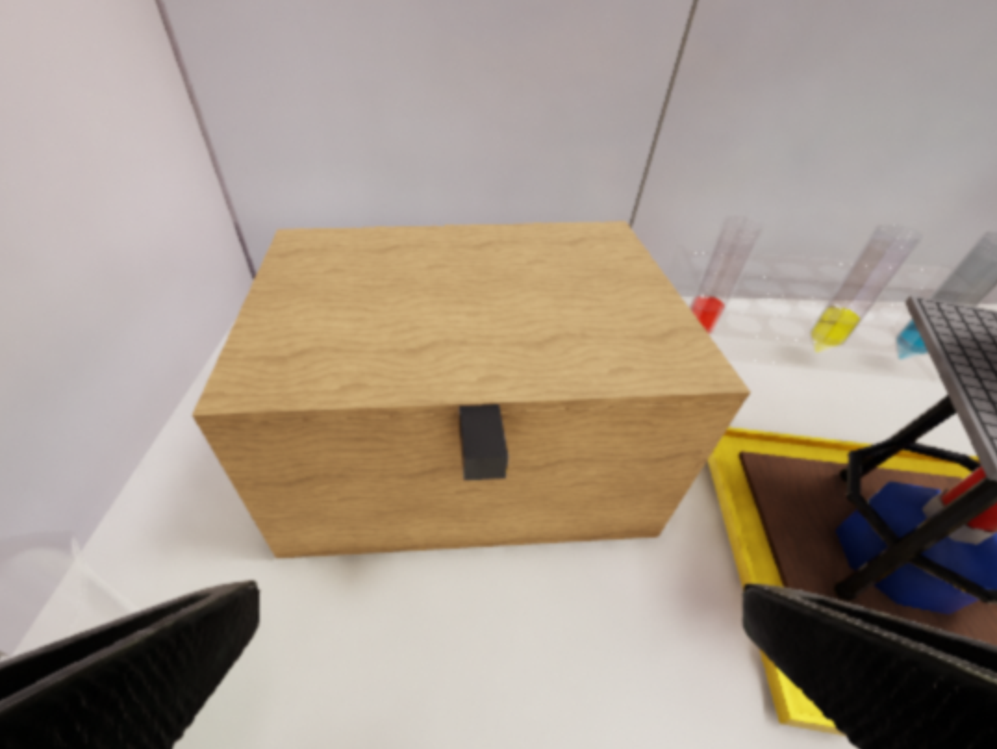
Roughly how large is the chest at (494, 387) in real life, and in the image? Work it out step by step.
Physical span: about 25.1 cm
Endpoints: (200, 395), (744, 382)
Span in pixels = sqrt((744 - 200)^2 + (395 - 382)^2) = 544 px
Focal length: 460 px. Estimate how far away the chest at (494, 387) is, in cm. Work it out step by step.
Distance = focal length * physical span / span in pixels = 460 * 25.1 / 544 = 21.2 cm
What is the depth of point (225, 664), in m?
0.077
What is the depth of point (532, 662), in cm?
25.5
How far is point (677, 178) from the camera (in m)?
0.433
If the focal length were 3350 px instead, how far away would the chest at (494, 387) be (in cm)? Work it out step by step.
Distance = focal length * physical span / span in pixels = 3350 * 25.1 / 544 = 154.6 cm
